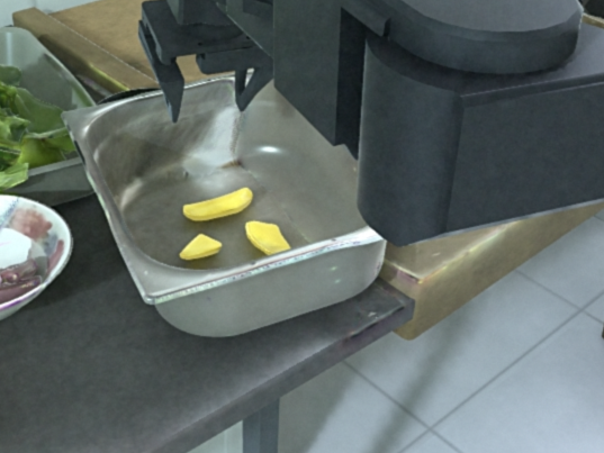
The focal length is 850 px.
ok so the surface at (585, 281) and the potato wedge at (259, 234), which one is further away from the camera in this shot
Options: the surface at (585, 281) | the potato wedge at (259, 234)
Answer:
the surface at (585, 281)
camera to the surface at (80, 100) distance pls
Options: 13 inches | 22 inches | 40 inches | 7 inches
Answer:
40 inches
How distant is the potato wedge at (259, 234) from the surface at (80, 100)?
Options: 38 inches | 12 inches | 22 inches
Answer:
12 inches
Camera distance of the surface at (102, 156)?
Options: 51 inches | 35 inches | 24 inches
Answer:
35 inches
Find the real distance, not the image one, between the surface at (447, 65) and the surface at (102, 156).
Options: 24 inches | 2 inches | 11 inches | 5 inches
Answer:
24 inches
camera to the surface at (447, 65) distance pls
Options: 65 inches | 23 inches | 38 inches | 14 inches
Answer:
14 inches
